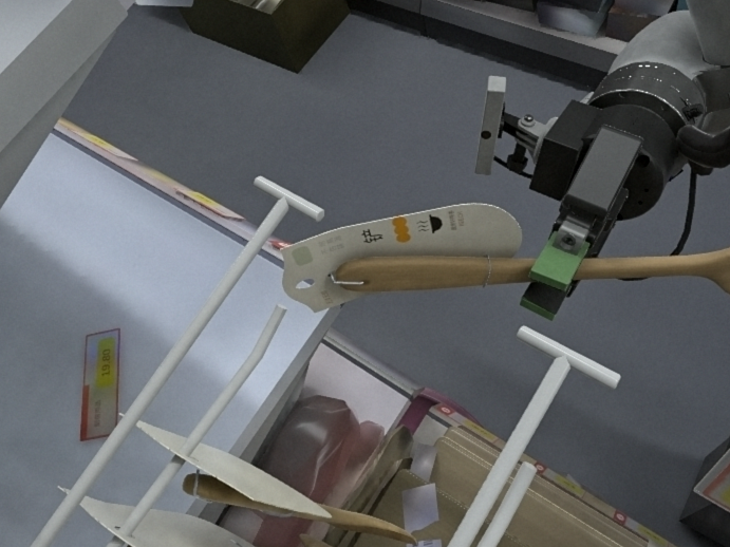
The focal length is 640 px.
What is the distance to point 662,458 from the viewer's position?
50.58 inches

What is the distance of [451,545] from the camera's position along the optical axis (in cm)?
18.7

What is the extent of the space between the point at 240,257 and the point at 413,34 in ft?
6.175

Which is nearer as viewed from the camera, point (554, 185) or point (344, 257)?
point (344, 257)

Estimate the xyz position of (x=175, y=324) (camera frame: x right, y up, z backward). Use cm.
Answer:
(-17.4, -4.7, -59.0)

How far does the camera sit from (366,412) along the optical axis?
870 millimetres

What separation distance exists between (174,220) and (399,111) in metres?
1.293

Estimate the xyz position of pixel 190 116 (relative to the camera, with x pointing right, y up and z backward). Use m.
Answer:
(-0.554, 0.500, -2.021)

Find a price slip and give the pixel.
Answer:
[105,383]

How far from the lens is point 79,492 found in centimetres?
22.0

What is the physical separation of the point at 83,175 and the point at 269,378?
34.2 centimetres

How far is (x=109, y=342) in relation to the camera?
1.958 ft

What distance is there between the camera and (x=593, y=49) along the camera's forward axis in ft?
5.195

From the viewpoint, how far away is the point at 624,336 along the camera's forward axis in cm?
140.7

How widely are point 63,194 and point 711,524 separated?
1.129m

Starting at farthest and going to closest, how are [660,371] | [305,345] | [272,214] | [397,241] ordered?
[660,371], [305,345], [397,241], [272,214]

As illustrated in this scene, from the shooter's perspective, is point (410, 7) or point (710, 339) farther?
point (410, 7)

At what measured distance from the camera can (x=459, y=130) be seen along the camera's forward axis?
5.758ft
